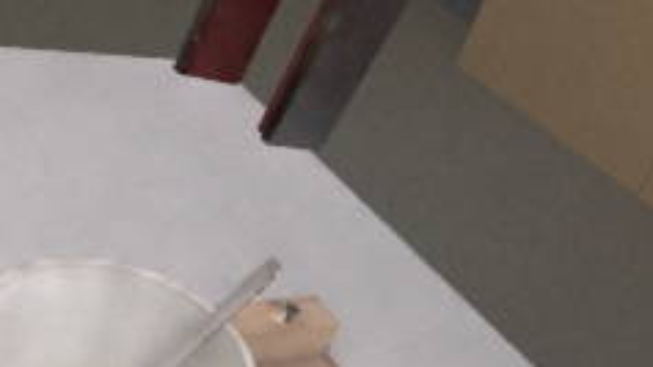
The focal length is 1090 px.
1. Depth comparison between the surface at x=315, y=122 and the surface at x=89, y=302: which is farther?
That's the surface at x=89, y=302.
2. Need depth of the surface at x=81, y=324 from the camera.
Its depth is about 38 cm.
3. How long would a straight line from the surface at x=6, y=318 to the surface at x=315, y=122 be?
It's about 12 cm.
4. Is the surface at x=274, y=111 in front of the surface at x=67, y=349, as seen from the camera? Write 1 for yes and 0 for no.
1
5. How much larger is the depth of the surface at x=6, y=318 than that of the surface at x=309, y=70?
The surface at x=6, y=318 is 6 cm farther back.
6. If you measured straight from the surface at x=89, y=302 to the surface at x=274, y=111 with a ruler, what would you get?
The distance is about 12 cm.
